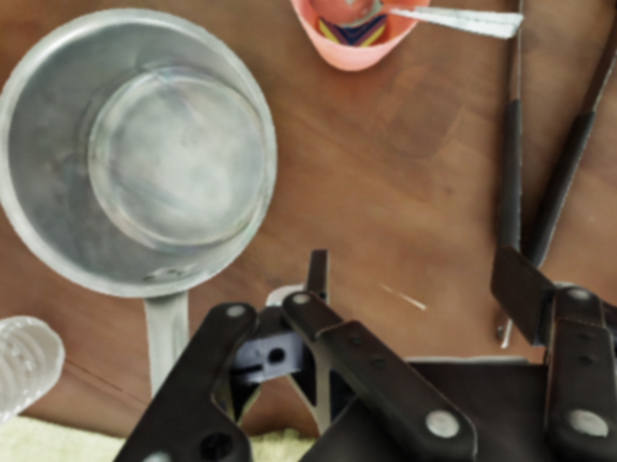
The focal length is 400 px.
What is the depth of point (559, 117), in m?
0.296
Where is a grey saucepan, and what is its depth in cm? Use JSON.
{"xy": [122, 106], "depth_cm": 29.0}
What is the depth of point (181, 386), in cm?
8.7
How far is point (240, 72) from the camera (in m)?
0.215
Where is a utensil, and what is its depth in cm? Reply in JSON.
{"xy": [338, 10], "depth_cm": 24.5}
